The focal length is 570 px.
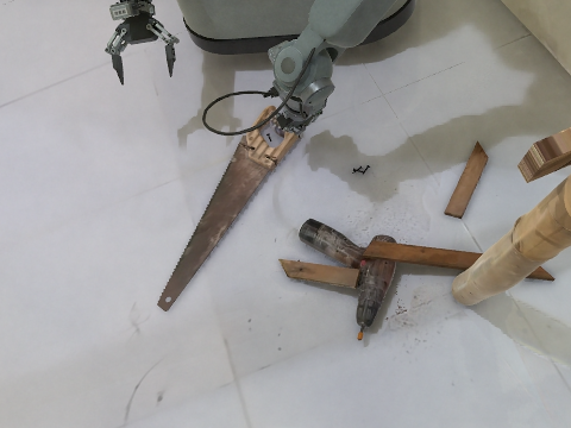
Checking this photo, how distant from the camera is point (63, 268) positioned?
4.043 ft

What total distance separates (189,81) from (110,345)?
0.708 metres

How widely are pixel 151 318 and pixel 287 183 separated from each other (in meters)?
0.396

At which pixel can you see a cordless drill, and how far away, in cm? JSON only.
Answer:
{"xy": [336, 247], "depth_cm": 106.4}

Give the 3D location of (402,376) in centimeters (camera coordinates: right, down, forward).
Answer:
(19.8, 27.4, 95.7)

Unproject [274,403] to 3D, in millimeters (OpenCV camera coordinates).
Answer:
(-20, 328, 978)

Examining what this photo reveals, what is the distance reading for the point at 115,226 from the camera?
1263 millimetres

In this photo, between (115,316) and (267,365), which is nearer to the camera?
(267,365)

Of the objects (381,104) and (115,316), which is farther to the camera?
(381,104)

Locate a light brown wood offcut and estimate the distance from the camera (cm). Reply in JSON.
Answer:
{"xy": [333, 278], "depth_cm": 103.9}

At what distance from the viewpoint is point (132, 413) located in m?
1.023

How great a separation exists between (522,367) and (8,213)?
1163 mm

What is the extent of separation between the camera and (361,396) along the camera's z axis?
3.128ft

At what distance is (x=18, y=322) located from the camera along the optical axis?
1.181m

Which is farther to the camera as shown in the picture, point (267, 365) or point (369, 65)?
point (369, 65)

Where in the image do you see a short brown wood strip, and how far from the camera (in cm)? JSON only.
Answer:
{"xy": [477, 159], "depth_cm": 114.2}

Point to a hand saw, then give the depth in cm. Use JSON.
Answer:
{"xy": [238, 172], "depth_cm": 125.5}

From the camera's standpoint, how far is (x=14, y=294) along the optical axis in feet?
4.012

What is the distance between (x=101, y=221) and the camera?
1.279 metres

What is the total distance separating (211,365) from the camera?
1.040m

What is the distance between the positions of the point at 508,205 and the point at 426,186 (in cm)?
15.9

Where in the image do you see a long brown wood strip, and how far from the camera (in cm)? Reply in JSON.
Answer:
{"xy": [409, 252], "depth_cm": 102.1}
